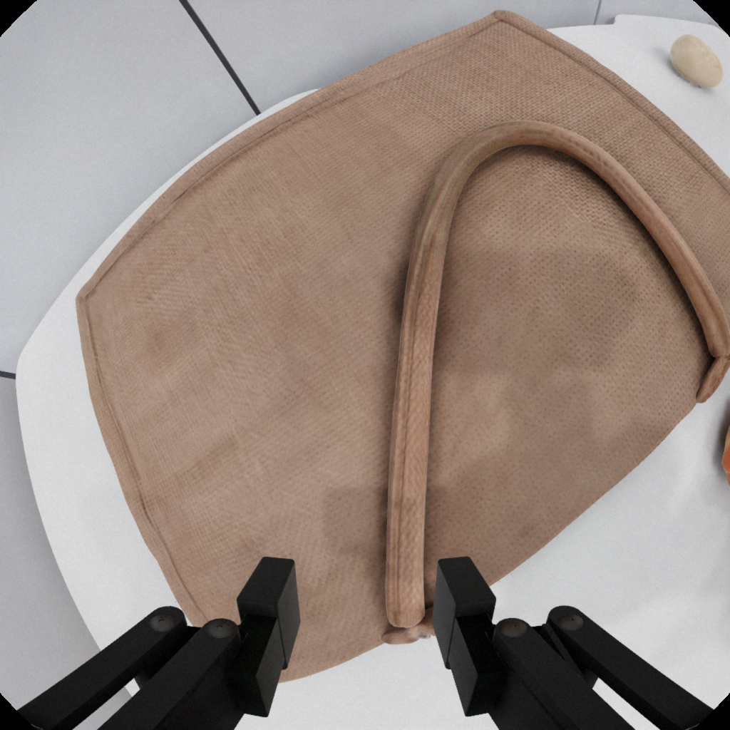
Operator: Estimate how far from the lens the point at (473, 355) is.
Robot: 124 mm
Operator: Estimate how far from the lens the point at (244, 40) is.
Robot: 136 mm
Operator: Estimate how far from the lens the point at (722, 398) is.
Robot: 108 mm
